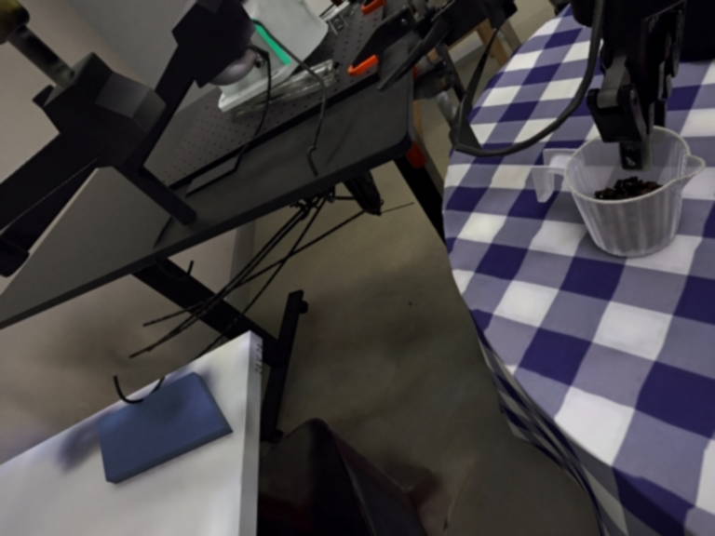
### How far is the spot at pixel column 382, row 66 from where the picture was taken? No need to be exact. Tell me briefly.
It's roughly 22 inches from the lens.

### Guess how far the spot at pixel column 617, row 140 is from the lens. No need to be exact. Tell me briefly.
The camera is 12 inches from the spot at pixel column 617, row 140.

### Is the blue box located at column 137, row 437 less than 30 inches from the camera? Reply YES or NO.
YES

### How big is the depth gap between the clear plastic measuring cup located at column 585, row 177 and the spot at pixel column 115, row 156? No need to be exact. Tell me briefly.
3 inches behind.

### Camera distance of the spot at pixel column 132, row 481? No need to be exact. Tell me briefly.
Its depth is about 21 inches.

